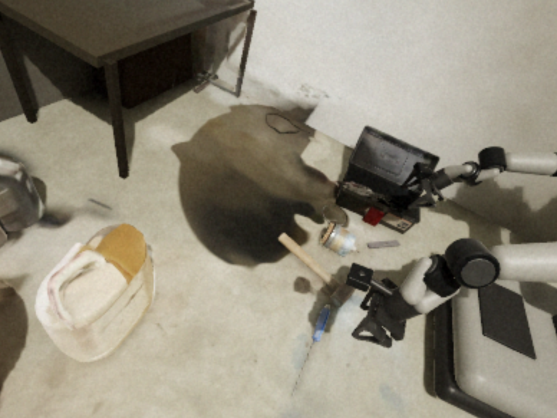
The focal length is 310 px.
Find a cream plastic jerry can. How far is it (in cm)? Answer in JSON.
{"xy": [92, 289], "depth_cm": 55.6}
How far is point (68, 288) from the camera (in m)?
0.55
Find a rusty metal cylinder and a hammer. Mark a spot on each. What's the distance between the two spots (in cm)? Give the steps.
Rusty metal cylinder: pixel (346, 242), depth: about 103.6 cm
Hammer: pixel (342, 289), depth: about 96.0 cm
Gap in the image plane: about 14.1 cm
Depth gap = 103.6 - 96.0 = 7.6 cm
Total distance = sqrt(gap in the image plane^2 + depth gap^2) = sqrt(14.1^2 + 7.6^2) = 16.0 cm
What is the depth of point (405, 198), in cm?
132.5
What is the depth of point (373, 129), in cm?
128.9
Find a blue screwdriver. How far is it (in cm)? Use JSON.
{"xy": [326, 312], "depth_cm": 91.1}
